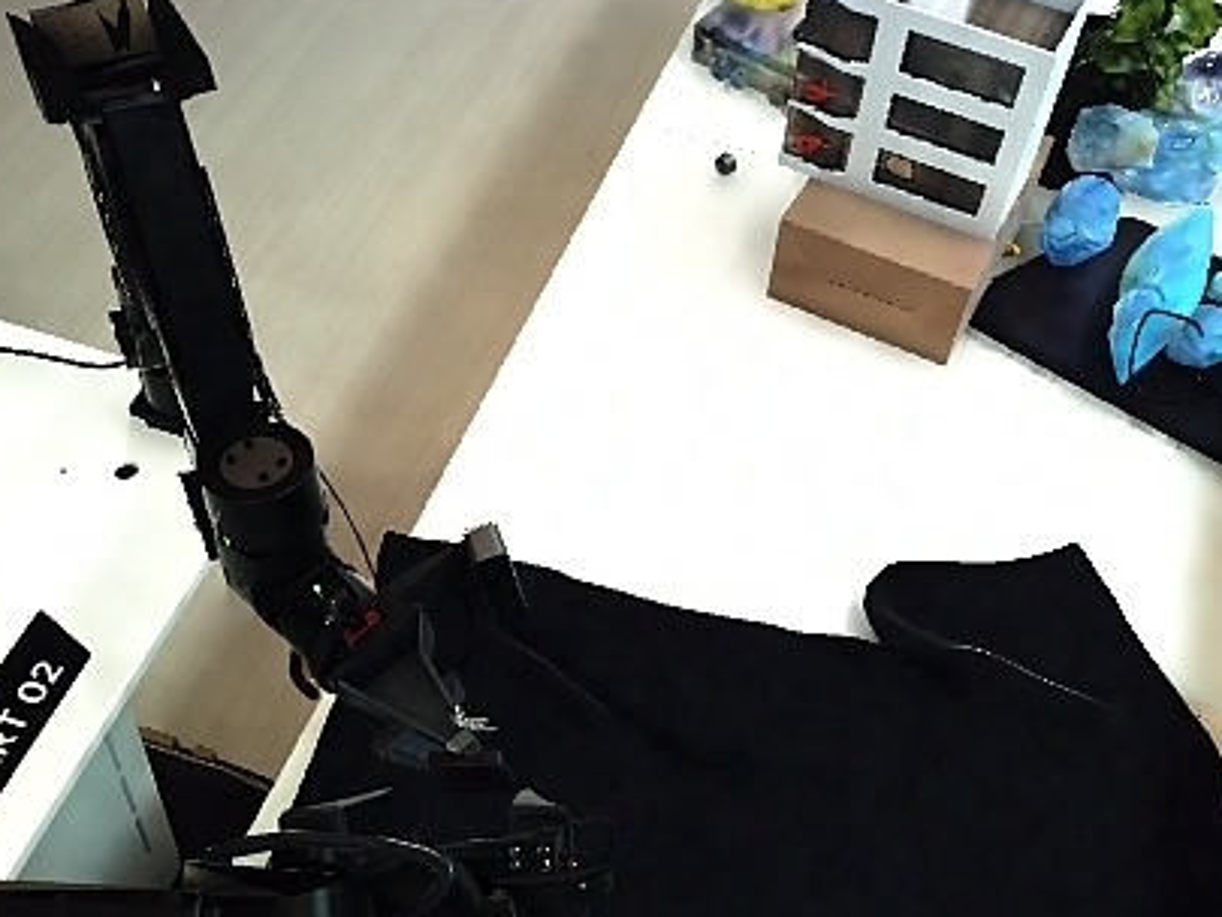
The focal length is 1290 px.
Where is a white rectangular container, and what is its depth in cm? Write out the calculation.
Location: (933, 95)
Endpoints: (802, 30), (1049, 120)
Size in the image = √((1049 − 802)² + (120 − 30)²) = 263 px
Real size ≈ 21.3 cm
Distance = focal length × real size / size in the image = 1290 × 21.3 / 263 = 104.5 cm
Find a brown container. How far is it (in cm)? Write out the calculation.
Location: (825, 251)
Endpoints: (810, 178), (1001, 253)
Size in the image = √((1001 − 810)² + (253 − 178)²) = 205 px
Real size ≈ 17.9 cm
Distance = focal length × real size / size in the image = 1290 × 17.9 / 205 = 112.6 cm
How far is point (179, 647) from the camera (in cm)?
179.9
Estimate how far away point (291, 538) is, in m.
0.703
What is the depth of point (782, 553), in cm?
101.3
